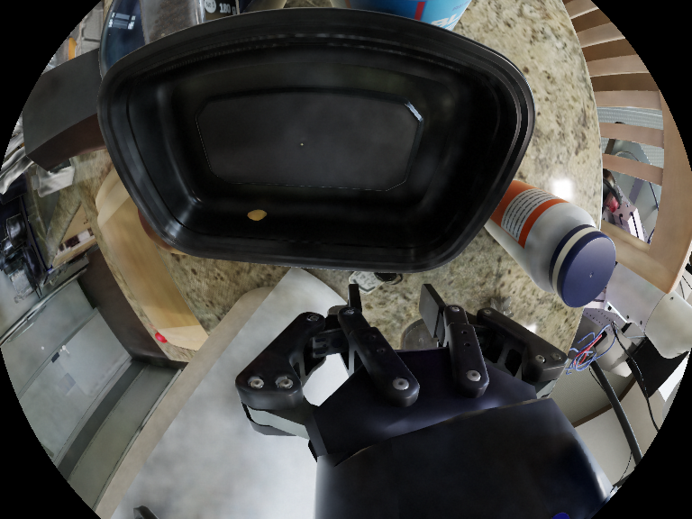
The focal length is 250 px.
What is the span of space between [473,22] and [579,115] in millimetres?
117

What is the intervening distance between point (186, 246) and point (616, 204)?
71.9 centimetres

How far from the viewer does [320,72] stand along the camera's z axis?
0.329 ft

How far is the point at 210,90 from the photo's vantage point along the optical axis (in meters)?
0.103

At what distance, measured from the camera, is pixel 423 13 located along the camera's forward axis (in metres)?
0.058

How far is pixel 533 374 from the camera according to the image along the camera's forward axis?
0.235 ft

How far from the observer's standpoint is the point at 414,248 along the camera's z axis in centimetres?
17.3

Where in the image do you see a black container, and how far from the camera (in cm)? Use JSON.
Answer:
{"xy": [218, 126], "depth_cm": 12.1}

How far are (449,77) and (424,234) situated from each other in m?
0.108

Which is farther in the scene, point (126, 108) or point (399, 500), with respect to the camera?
point (126, 108)

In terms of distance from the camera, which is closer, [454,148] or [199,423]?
[199,423]

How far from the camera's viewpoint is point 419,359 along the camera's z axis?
89mm

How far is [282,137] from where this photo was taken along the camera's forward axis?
131mm

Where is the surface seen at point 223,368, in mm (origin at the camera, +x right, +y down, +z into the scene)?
(-65, 58, 111)

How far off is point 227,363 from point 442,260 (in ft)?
0.494

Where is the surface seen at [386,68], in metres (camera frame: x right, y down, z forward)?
(0.020, -0.096, 0.097)

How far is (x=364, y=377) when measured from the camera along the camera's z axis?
80mm

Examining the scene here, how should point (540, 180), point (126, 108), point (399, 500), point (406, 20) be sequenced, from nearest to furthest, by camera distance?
point (399, 500) < point (406, 20) < point (126, 108) < point (540, 180)
